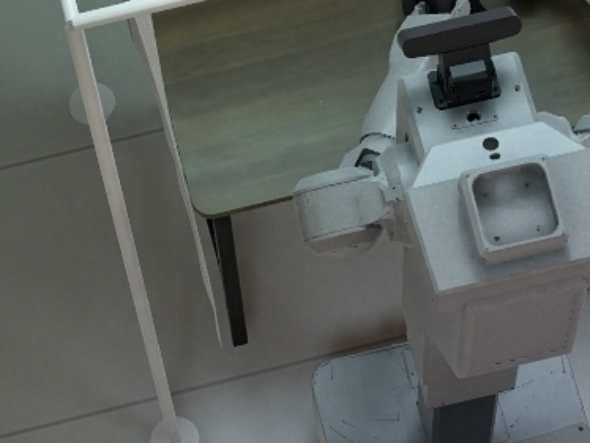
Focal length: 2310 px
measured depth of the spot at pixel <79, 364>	4.81 metres.
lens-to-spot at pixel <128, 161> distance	5.00 metres.
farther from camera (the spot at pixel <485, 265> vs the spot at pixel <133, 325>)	The spot at pixel <133, 325>.
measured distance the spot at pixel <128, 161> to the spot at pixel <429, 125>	1.73 metres.
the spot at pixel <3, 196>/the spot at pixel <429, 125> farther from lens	The spot at pixel <3, 196>.
